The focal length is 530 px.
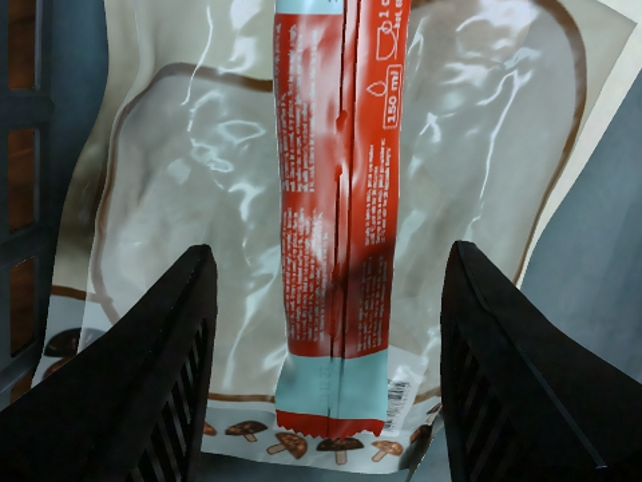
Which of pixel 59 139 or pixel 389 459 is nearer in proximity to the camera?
pixel 59 139

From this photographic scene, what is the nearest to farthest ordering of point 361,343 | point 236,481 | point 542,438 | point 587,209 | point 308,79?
point 542,438 → point 308,79 → point 361,343 → point 587,209 → point 236,481

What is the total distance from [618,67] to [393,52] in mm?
58

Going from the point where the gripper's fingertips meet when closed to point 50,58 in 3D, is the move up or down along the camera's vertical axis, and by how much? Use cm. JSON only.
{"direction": "up", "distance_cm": 5.4}

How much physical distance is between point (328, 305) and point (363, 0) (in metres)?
0.070

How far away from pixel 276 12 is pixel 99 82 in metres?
0.068

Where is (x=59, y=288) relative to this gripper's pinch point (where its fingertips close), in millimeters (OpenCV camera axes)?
(-72, 7, 33)

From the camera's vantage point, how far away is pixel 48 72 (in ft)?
0.455

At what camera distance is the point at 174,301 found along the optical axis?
3.29 inches

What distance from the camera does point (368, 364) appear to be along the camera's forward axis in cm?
14.0

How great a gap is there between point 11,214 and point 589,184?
19.9 centimetres

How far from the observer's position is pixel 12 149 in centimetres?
18.7

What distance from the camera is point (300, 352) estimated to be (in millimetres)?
138

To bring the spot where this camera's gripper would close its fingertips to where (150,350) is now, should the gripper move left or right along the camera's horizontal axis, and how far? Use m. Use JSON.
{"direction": "left", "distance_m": 0.024}

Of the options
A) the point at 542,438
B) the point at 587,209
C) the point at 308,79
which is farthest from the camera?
the point at 587,209

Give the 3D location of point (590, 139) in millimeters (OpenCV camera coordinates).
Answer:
(70, -26, 139)

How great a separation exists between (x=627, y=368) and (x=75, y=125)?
0.643ft

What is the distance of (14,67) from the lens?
179mm

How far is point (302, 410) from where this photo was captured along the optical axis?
151 mm

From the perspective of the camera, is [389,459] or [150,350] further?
[389,459]

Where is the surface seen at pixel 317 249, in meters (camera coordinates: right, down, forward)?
(-0.001, 0.002, 0.130)

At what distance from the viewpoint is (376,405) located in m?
0.147

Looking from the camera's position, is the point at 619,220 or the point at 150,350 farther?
the point at 619,220

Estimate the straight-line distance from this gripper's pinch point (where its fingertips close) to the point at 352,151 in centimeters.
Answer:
2.9

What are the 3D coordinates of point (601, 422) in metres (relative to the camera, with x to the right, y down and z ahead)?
(0.029, 0.019, 0.056)

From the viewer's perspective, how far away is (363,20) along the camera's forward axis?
111mm

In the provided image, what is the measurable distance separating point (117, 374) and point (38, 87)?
102 millimetres
